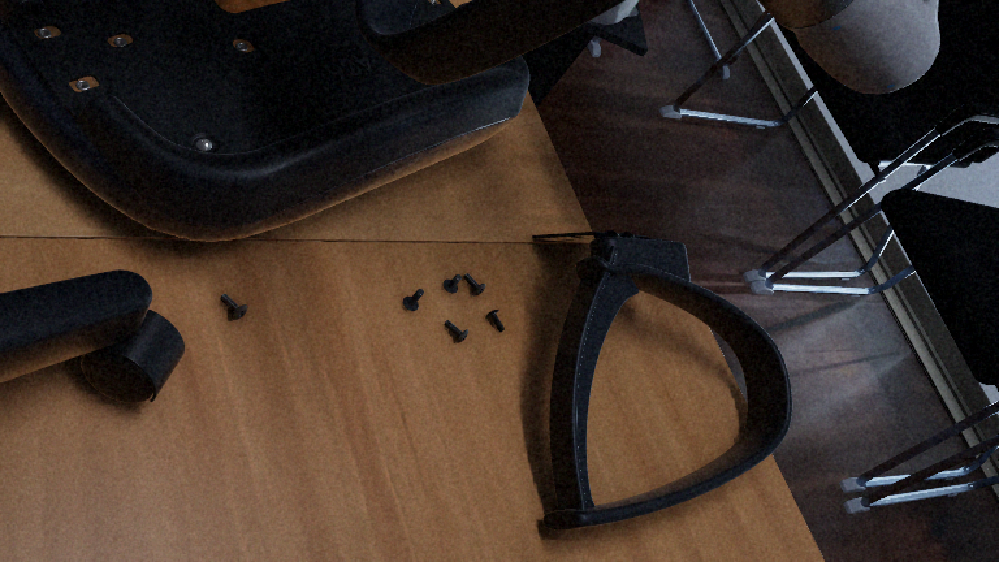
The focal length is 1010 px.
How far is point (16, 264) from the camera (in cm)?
70.3
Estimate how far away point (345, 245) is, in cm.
87.0
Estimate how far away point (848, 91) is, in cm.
233.0
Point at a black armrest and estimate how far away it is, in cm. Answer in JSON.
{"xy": [582, 345], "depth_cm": 83.6}
